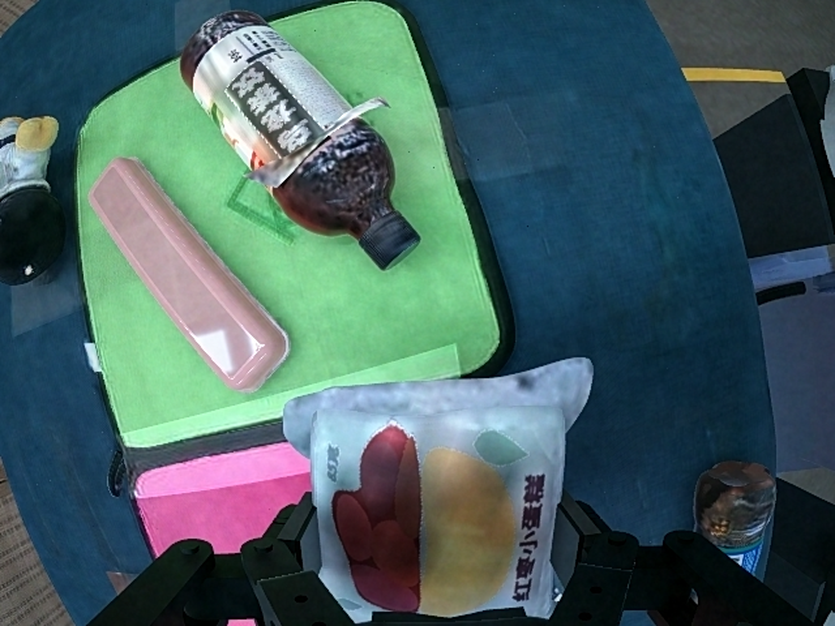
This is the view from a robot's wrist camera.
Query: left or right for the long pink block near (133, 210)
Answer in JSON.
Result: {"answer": "left"}
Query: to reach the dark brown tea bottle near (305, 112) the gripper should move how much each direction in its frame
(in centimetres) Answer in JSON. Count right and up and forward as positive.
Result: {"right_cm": -6.1, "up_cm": 17.0, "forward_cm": 5.3}
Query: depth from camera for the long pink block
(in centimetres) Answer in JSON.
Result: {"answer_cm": 23.1}
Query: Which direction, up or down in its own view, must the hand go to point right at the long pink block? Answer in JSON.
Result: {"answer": "up"}
